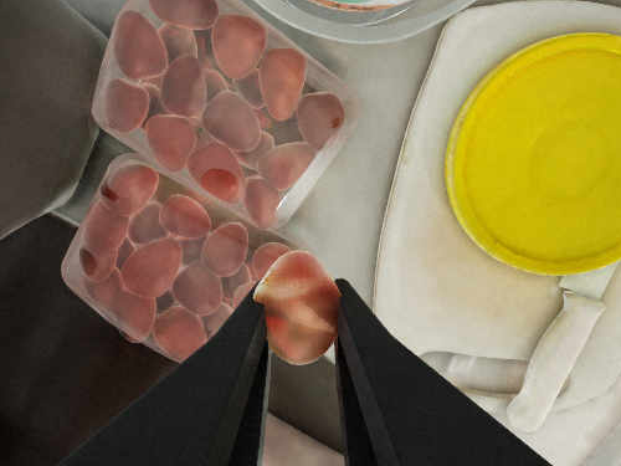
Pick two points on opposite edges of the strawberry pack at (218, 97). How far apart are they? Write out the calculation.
Real size: about 14.7 cm
Endpoints: (114, 22), (322, 173)
Size in pixels = sqrt((322 - 114)^2 + (173 - 22)^2) = 257 px
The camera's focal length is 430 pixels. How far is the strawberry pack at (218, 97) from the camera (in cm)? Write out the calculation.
Distance = focal length * real size / size in pixels = 430 * 14.7 / 257 = 24.6 cm
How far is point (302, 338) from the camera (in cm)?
9.9
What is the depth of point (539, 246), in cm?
30.9
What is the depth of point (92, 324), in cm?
34.0
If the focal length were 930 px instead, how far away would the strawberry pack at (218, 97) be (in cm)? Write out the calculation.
Distance = focal length * real size / size in pixels = 930 * 14.7 / 257 = 53.2 cm
